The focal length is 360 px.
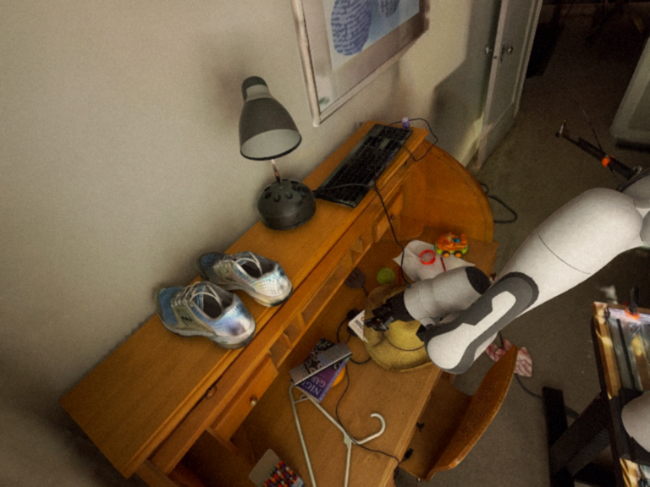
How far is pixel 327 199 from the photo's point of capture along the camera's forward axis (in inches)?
40.82

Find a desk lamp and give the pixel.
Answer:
(276, 128)

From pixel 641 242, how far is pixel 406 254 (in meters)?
0.841

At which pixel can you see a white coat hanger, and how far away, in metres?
[348, 441], 0.959 metres

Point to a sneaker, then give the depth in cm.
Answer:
(199,315), 71.7 cm

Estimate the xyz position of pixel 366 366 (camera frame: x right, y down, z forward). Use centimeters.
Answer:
(13.1, 38.4, 111.0)

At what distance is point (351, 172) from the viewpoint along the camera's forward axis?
43.13 inches

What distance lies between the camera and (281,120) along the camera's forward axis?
634 mm

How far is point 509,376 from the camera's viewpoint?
97.8cm

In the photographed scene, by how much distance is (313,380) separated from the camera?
3.370ft

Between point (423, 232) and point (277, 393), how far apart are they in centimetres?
84.9

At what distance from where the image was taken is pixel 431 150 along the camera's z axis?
126.8cm

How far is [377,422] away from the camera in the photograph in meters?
0.989

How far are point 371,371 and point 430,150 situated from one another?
78.3 centimetres

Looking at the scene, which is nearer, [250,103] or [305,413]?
[250,103]

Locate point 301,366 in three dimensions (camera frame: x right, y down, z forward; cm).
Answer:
(-6.8, 36.1, 104.3)

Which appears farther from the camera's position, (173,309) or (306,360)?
(306,360)

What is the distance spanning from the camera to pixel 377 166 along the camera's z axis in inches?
43.47

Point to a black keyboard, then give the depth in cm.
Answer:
[349, 172], 110.1 cm

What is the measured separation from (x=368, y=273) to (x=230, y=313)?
0.766 metres

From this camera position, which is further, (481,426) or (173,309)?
(481,426)
